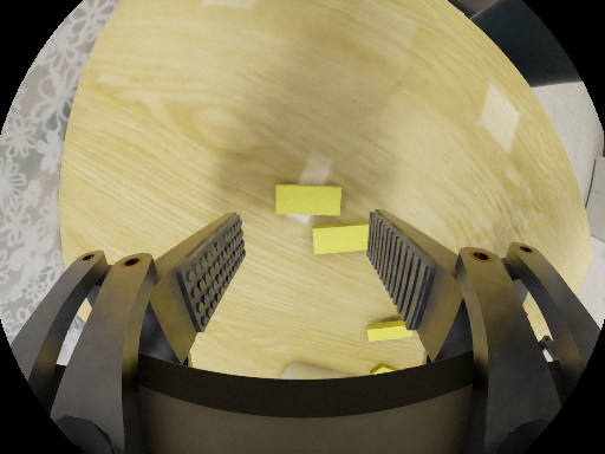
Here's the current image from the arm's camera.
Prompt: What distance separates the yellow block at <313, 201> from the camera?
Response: About 5.9 in

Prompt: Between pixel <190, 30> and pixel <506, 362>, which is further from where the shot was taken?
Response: Pixel <190, 30>

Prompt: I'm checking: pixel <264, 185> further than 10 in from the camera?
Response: No

